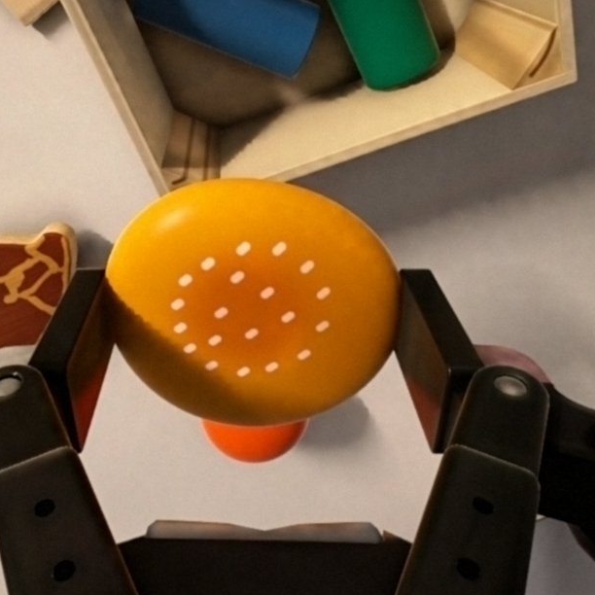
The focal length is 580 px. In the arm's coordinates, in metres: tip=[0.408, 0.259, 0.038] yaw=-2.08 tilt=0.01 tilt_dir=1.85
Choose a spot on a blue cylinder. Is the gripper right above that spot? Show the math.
Blue cylinder: pixel (186, 10)
Where the gripper would land: (250, 147)
Error right in the image ≈ -0.021 m
Error up in the image ≈ 0.058 m
Image right, in the arm's axes = (cos(yaw), sin(yaw)) = (cos(-2.08), sin(-2.08)) = (-0.487, -0.873)
Image up, in the arm's axes = (-sin(yaw), cos(yaw)) = (0.873, -0.487)
Move = error right * image right + error up * image up = -0.021 * (-0.487, -0.873) + 0.058 * (0.873, -0.487) = (0.061, -0.010) m
Target = tip + move = (0.408, 0.259) + (0.061, -0.010) = (0.469, 0.249) m
Length of the move = sqrt(0.061^2 + (-0.010)^2) = 0.062 m
Lined up (within 0.02 m)? 0.062 >= 0.02, so no
